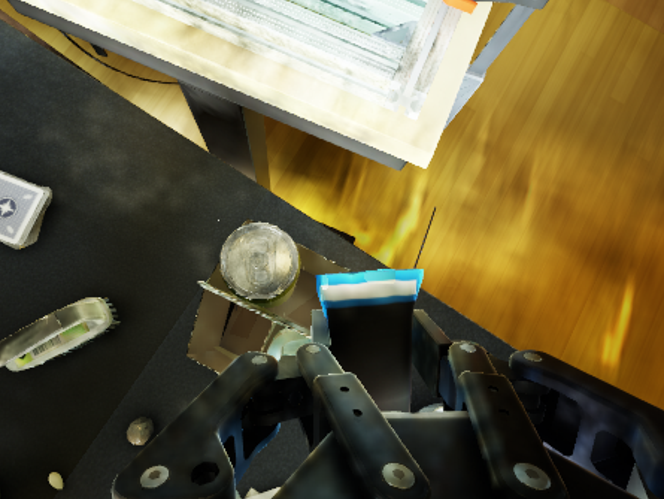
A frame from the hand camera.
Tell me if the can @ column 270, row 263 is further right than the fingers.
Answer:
No
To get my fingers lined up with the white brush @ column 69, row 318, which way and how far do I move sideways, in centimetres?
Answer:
I'd say 23.6 cm to the left.
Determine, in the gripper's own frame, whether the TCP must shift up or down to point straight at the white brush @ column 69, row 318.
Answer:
Shift down.
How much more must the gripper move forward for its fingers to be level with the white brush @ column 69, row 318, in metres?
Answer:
About 0.139 m.
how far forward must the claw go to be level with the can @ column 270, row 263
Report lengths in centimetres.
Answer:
Around 8.6 cm to go.
